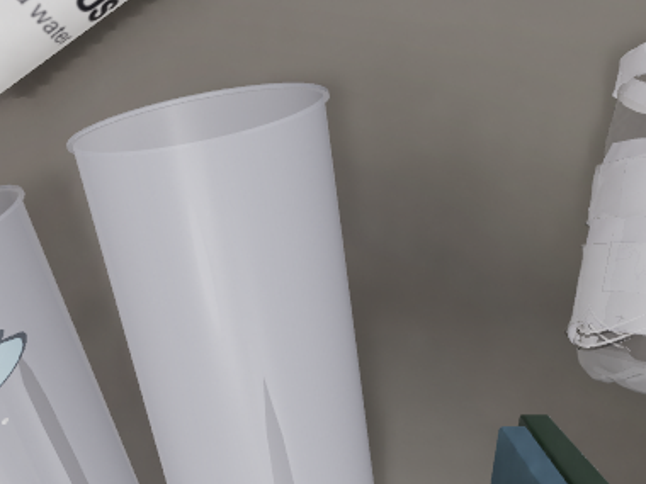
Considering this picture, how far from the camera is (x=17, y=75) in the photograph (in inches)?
9.19

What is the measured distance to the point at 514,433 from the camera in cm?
9.1

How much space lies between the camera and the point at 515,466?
88 millimetres

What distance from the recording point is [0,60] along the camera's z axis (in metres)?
0.22
